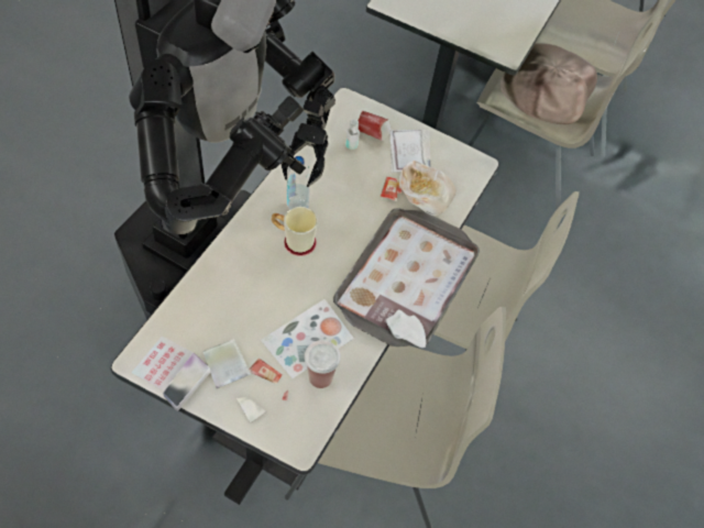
nearer the camera? the paper food bag located at column 438, row 198 or the chair located at column 605, row 87
Answer in JSON. -> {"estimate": "paper food bag"}
What depth would a depth sensor at the camera report for the white illustrated sheet located at column 312, row 328 (m)? Answer in JSON. -> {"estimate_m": 2.21}
From the chair located at column 605, row 87, how far is the spot at column 139, row 69 (m)? Answer in JSON. -> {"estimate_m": 1.92}
Is distance camera to the pink bag located at column 565, row 95 smaller than 2.1 m? Answer in JSON. -> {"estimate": false}
Is the printed tray liner located at column 415, row 274 nearer than 4 m to the camera or not? Answer in JSON. -> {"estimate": true}
